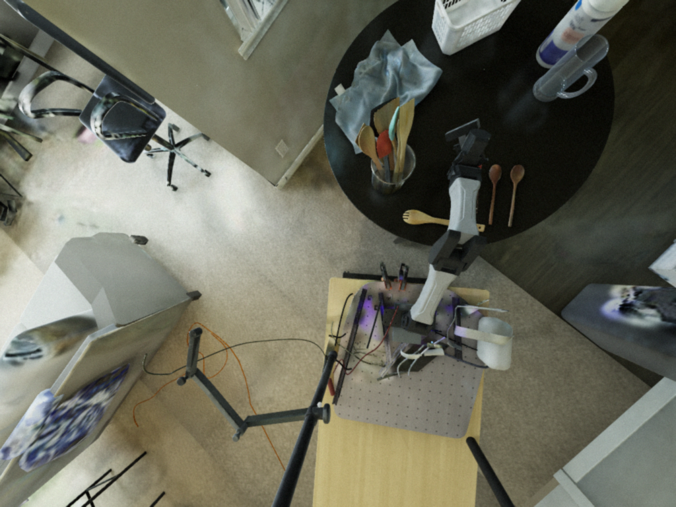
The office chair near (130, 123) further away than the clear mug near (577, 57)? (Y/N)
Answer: Y.
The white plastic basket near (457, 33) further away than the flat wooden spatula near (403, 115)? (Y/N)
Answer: Y.
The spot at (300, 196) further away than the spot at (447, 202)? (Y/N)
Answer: Y.
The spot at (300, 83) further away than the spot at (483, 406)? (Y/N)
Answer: N.
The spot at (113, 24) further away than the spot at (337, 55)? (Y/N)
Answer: N.
